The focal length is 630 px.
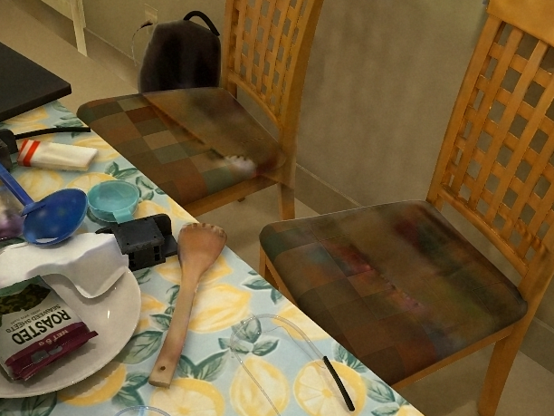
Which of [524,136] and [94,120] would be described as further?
[94,120]

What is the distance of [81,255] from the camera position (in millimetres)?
747

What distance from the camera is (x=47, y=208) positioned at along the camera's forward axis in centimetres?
81.7

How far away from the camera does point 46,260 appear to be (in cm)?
75.1

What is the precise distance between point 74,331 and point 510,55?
939 mm

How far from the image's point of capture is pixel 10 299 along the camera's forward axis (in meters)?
0.69

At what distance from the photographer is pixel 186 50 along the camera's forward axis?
5.887 ft

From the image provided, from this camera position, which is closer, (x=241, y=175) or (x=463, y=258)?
(x=463, y=258)

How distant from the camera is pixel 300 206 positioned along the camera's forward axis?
6.879 feet

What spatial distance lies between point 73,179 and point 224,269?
0.28 meters

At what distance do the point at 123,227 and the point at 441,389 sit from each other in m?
1.08

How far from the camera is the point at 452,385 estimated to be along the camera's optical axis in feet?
5.18

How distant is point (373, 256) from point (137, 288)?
656mm

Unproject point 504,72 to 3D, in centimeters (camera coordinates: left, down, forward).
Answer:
(-43.9, -26.0, 120.4)

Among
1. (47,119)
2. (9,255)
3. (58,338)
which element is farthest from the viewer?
(47,119)

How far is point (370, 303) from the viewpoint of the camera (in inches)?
46.23

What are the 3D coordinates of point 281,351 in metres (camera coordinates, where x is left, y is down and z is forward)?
(-0.006, 0.162, 0.708)
